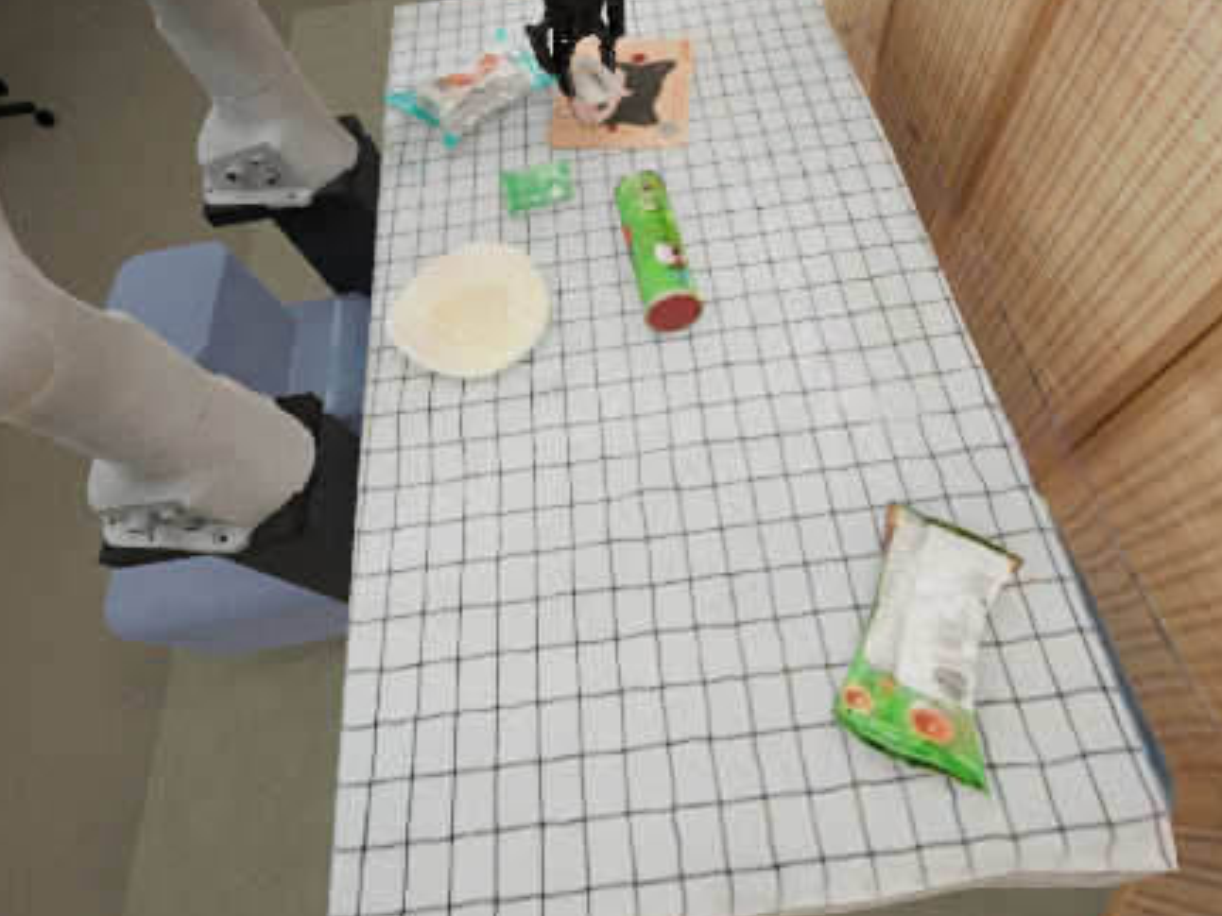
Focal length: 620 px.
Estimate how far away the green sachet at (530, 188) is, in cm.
87.8
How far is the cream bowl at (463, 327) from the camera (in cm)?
76.5
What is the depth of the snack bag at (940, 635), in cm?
54.5
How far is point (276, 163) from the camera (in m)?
0.85
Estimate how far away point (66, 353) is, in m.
0.41
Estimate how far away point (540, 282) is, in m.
0.78
